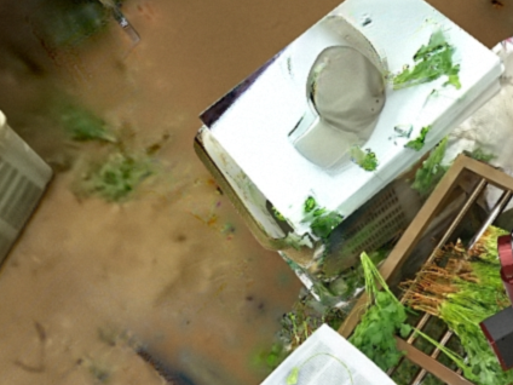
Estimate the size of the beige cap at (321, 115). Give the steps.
Physical size: about 25.2 cm
Endpoints: (294, 147), (370, 61)
Size in pixels = sqrt((370 - 294)^2 + (147 - 61)^2) = 115 px
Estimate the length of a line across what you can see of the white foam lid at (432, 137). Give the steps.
Physical size: about 47.7 cm
Endpoints: (332, 219), (499, 83)
Size in pixels = sqrt((499 - 332)^2 + (219 - 83)^2) = 215 px
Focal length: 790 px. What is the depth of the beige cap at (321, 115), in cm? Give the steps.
Distance from the camera = focal length * physical size / size in pixels = 790 * 25.2 / 115 = 173.1 cm
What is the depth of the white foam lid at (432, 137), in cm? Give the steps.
Distance from the camera = focal length * physical size / size in pixels = 790 * 47.7 / 215 = 175.3 cm
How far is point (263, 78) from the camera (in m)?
1.875
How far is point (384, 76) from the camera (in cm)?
177.3
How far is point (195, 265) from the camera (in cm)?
269.6
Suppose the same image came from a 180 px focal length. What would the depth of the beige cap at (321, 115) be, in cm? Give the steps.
Distance from the camera = focal length * physical size / size in pixels = 180 * 25.2 / 115 = 39.4 cm
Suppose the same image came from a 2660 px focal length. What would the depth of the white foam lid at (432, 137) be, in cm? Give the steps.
Distance from the camera = focal length * physical size / size in pixels = 2660 * 47.7 / 215 = 590.1 cm
